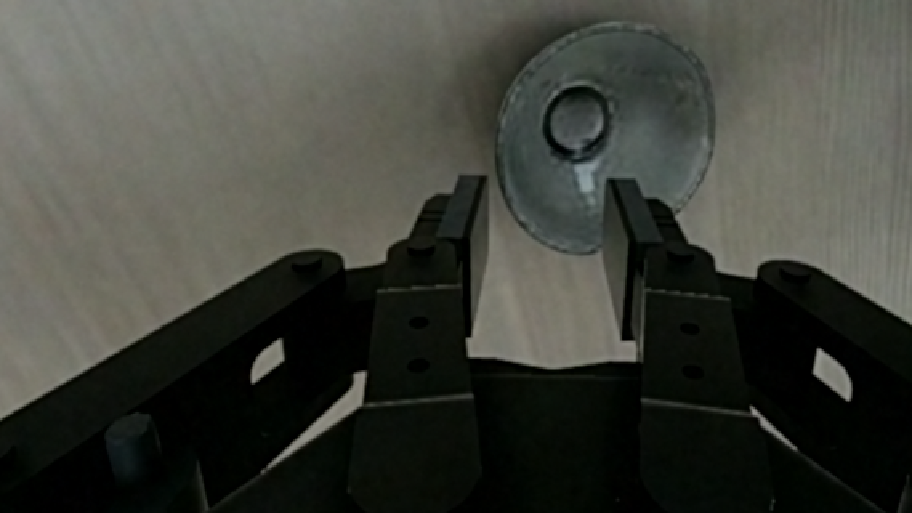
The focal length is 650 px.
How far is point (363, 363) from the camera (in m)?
0.112
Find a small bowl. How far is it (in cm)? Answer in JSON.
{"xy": [605, 116], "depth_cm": 22.1}
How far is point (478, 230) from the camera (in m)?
0.137
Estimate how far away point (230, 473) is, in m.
0.092
